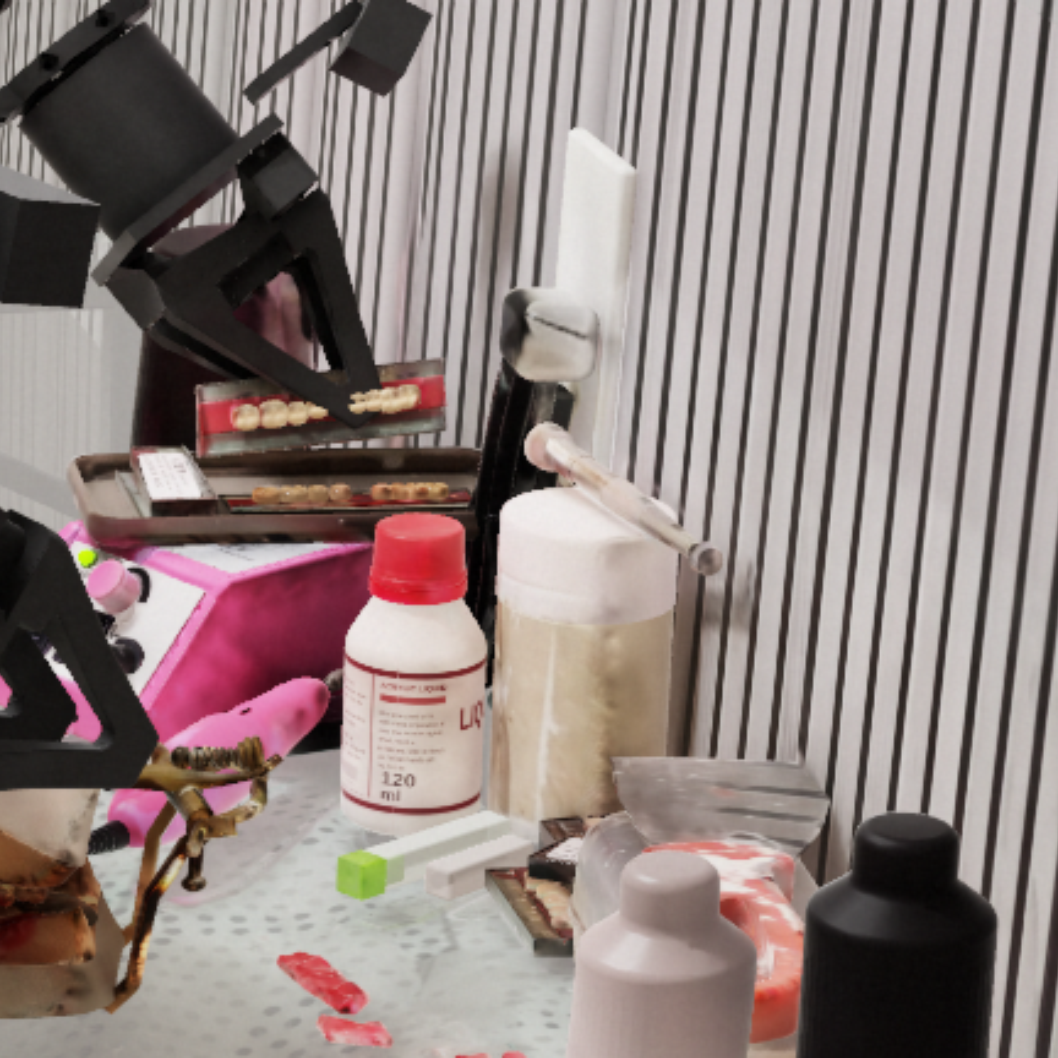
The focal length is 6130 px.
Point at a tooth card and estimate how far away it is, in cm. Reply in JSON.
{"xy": [255, 402], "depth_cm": 210.0}
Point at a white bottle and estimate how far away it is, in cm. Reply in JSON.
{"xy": [415, 772], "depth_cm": 195.4}
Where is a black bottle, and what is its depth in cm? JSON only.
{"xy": [907, 939], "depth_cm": 148.2}
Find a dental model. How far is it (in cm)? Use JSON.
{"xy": [1, 887], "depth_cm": 179.9}
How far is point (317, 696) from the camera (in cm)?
202.4
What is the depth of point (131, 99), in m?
2.08
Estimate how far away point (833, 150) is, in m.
1.83
